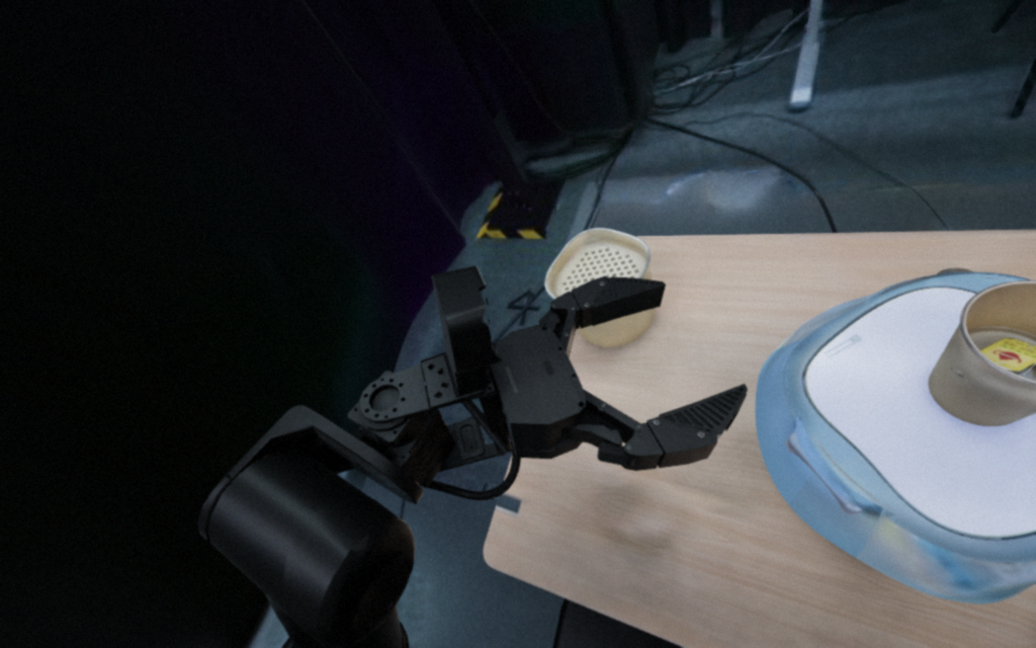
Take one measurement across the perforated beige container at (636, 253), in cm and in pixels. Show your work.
Physical span ≈ 15.2 cm
Edge pixels: (548, 269), (647, 246)
Apparent span = √((647 - 548)² + (269 - 246)²) = 102 px
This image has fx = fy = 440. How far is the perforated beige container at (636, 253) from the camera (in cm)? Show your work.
Distance from the camera = focal length × physical span / apparent span = 440 × 15.2 / 102 = 65.6 cm
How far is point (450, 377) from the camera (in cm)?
29.3
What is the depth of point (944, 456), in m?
0.29
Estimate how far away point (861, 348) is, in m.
0.35
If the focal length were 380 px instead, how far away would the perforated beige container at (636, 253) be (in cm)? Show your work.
Distance from the camera = focal length × physical span / apparent span = 380 × 15.2 / 102 = 56.6 cm
